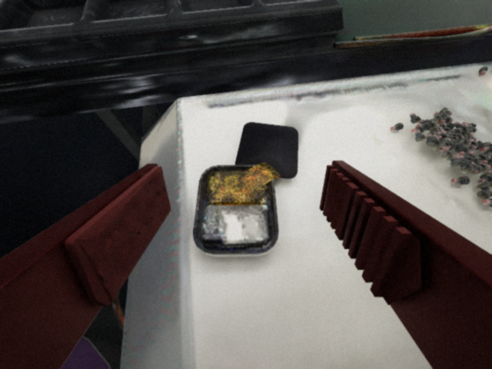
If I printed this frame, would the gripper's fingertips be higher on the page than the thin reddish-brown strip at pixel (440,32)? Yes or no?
no
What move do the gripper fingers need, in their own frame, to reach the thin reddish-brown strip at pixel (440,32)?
right by 17.6 centimetres / up by 8.5 centimetres / forward by 14.4 centimetres
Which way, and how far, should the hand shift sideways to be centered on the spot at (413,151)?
right by 10.6 centimetres
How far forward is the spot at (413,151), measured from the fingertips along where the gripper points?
4.5 centimetres
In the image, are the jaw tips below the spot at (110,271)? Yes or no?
no
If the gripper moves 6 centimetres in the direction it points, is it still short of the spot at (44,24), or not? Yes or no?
yes
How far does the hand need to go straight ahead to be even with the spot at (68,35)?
8.2 centimetres
